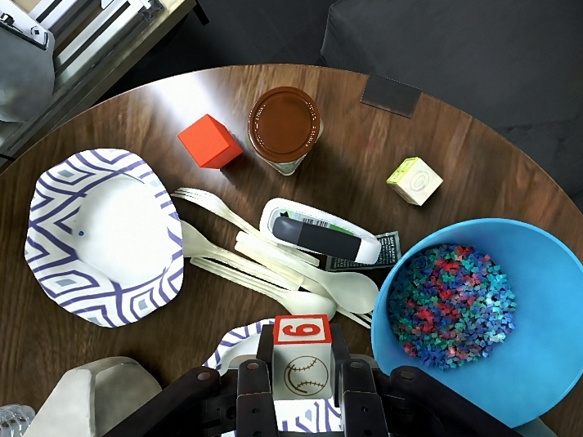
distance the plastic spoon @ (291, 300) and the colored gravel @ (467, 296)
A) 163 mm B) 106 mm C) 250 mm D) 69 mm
A) 163 mm
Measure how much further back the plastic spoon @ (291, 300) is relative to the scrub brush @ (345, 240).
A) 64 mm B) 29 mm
A) 64 mm
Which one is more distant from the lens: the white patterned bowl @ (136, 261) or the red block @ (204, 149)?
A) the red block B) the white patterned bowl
B) the white patterned bowl
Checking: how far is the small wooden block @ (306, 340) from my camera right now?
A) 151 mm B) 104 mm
A) 151 mm
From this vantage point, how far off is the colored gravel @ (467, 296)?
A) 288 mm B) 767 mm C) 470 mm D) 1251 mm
A) 288 mm
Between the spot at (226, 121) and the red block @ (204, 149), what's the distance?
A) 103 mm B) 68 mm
B) 68 mm
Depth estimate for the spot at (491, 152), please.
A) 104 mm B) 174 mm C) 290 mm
C) 290 mm
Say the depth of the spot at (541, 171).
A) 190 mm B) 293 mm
B) 293 mm
